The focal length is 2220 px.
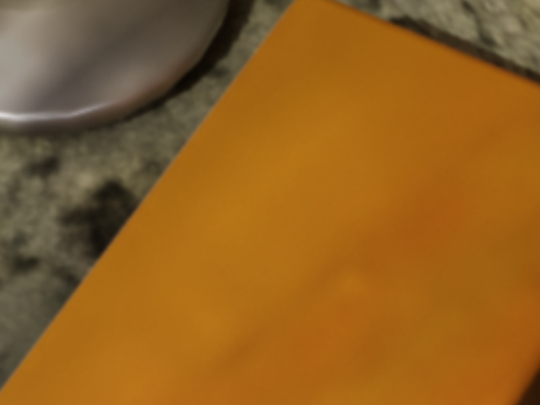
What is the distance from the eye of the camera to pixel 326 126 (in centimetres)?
34.0

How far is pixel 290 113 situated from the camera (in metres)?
0.342

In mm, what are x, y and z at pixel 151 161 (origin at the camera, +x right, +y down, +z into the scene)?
(-20, -7, 370)

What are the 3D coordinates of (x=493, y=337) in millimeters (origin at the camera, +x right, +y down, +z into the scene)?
(32, 19, 318)

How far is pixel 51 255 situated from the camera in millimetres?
359

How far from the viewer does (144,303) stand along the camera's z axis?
32.3 cm

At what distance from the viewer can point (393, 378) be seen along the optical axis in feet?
1.034

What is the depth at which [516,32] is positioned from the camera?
14.21 inches

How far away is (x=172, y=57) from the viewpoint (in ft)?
1.219

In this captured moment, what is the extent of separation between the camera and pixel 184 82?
0.379 m

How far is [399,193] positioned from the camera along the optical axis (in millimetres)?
333

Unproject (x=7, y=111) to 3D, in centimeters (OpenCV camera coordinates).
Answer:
(-4.3, -1.5, 36.6)
